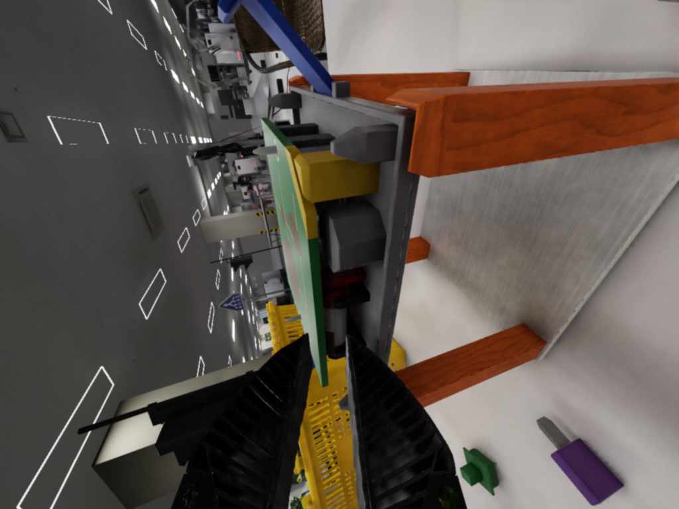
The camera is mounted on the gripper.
Q1. Which object lies further away from the lens, the keypad at (372, 236) or the surface at (650, 507)?
A1. the surface at (650, 507)

Q2. From this vantage point, how far off is the surface at (331, 136) in metres? A rough figure will do.
A2. 0.12 m

Q3. how about the green key at (476, 463), is it farther than 0.2 m from the camera
Answer yes or no.
A3. yes

Q4. What is the depth value of the stand at (499, 174) in metres? A rough figure will do.
A4. 0.18 m

Q5. How far does the keypad at (372, 236) sit from the stand at (499, 174) in metres? A rough figure will do.
A5. 0.14 m

Q6. how far away is the purple key at (593, 488) from the camera in this shot
Answer in metres. A rough figure will do.
A6. 0.16 m

Q7. Give the depth of the board at (300, 211) relative to the camera. Answer in metres. A rough figure will do.
A7. 0.10 m

